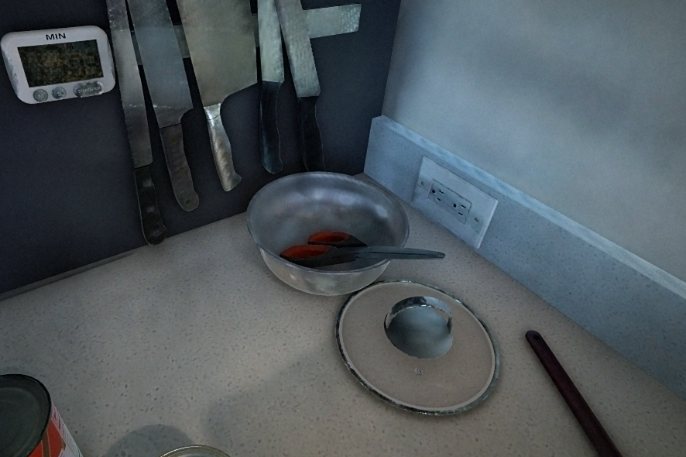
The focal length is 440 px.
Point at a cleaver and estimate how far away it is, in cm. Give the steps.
Location: (222, 64)
Edge pixels: (195, 80), (256, 65)
Apparent size = sqrt((256 - 195)^2 + (80 - 65)^2) = 63 px
Real size: about 7.5 cm
Depth = focal length * real size / apparent size = 440 * 7.5 / 63 = 52.4 cm
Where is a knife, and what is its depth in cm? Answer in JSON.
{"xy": [145, 201], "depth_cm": 52.1}
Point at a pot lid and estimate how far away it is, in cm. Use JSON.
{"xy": [383, 331], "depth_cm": 46.4}
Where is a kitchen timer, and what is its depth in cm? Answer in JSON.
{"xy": [80, 68], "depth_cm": 39.6}
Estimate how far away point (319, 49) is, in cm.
56.8
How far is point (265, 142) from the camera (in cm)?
57.7
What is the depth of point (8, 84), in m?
0.403
